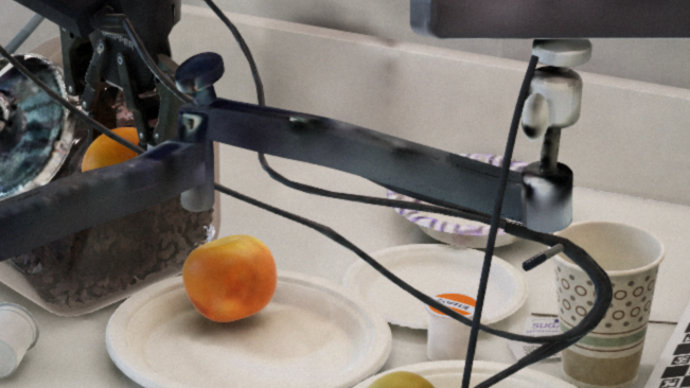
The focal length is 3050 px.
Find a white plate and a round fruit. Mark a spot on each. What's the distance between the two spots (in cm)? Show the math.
White plate: pixel (244, 369), depth ~ 236.4 cm
Round fruit: pixel (230, 263), depth ~ 238.7 cm
Offset in the image plane ~ 8.2 cm
Depth offset = 238.7 - 236.4 = 2.3 cm
Straight-line distance = sqrt(offset in the image plane**2 + depth offset**2) = sqrt(8.2**2 + 2.3**2) = 8.5 cm
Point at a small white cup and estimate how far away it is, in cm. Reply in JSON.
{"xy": [13, 332], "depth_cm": 234.7}
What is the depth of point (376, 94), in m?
2.717
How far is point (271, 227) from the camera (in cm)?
259.9
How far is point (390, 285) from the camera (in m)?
2.502
